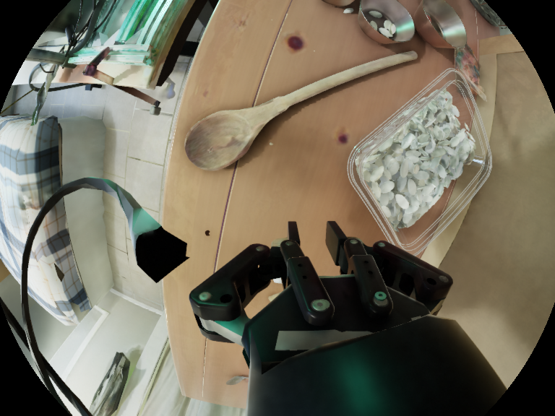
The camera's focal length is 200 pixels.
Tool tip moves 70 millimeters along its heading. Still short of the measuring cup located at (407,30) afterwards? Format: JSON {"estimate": false}
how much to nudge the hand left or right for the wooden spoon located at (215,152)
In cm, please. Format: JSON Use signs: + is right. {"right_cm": -9.3}
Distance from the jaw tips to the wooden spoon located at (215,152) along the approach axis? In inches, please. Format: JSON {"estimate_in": 2.2}
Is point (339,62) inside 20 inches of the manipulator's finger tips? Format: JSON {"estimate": true}
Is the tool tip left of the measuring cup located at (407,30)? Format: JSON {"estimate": true}
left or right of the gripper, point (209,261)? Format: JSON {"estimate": "left"}
